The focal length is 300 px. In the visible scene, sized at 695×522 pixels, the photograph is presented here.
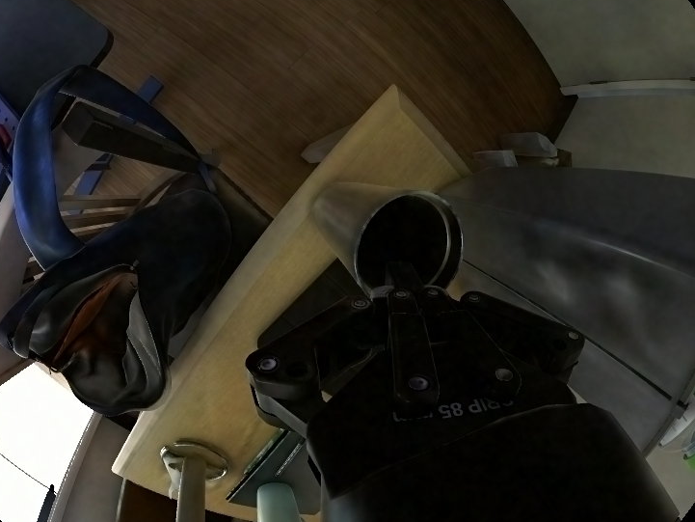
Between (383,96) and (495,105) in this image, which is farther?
(495,105)

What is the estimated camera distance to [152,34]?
0.722 metres

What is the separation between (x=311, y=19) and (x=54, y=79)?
3.488ft

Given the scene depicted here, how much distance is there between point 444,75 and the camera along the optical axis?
3.572ft

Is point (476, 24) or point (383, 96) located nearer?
point (383, 96)

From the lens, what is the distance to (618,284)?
146 millimetres

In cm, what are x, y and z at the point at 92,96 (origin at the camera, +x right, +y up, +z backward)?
(-31.5, 20.2, -22.9)

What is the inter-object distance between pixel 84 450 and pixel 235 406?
1.217 metres

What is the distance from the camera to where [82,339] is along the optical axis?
13.46 inches

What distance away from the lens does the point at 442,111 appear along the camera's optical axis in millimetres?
1137

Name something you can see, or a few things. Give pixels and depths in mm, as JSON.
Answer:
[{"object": "dark backpack", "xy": [116, 315], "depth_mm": 400}, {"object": "silver holder", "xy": [213, 478], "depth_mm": 435}]

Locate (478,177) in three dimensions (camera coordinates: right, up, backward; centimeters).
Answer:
(17.9, 11.4, -36.8)

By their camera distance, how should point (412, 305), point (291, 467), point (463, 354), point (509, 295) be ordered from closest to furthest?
point (463, 354) → point (412, 305) → point (509, 295) → point (291, 467)

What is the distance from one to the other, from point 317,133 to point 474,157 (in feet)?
2.395

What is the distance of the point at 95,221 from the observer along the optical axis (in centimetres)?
37.0

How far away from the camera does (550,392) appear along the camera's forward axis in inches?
2.72

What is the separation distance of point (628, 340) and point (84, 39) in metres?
0.634

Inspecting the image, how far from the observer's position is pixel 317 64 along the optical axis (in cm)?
94.9
